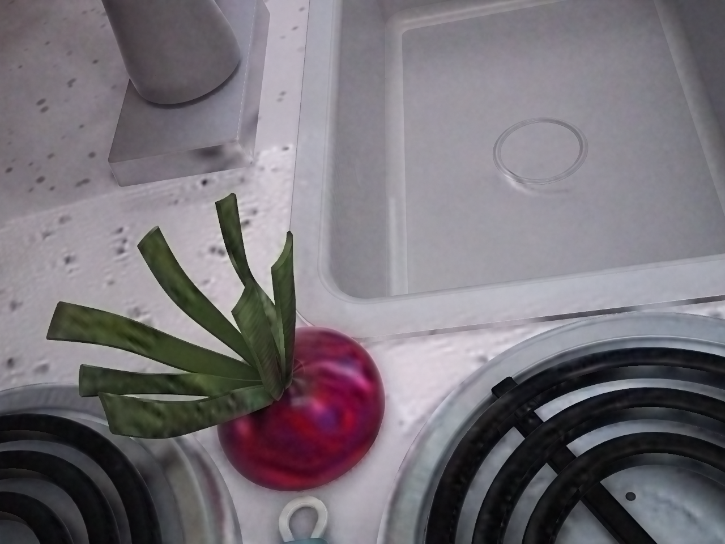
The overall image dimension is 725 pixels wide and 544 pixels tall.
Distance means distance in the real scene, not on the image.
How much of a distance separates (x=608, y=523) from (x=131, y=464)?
0.392ft

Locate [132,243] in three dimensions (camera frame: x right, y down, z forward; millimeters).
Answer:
(-80, -10, 286)

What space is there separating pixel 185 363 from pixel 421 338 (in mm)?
72

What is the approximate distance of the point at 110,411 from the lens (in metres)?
0.150

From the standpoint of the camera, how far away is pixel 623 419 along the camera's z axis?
0.194m

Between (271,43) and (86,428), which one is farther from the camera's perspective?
(271,43)

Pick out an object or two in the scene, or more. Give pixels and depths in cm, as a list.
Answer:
- pasta server (321, 522): 20.4 cm
- purple onion (288, 387): 21.2 cm

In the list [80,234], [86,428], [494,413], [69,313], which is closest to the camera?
[69,313]

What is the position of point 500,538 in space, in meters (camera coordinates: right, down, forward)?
(0.031, 0.059, 0.181)

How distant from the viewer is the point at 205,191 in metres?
0.294

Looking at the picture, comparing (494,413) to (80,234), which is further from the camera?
(80,234)

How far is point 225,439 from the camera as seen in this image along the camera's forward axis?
0.724 feet

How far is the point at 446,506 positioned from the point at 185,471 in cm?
7.1

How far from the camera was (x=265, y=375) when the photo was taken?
18.6 cm

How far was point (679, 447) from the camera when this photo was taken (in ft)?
0.597

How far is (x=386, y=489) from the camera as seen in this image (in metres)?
0.212

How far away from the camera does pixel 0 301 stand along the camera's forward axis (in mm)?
284

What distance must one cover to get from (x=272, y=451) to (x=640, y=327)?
0.099 meters
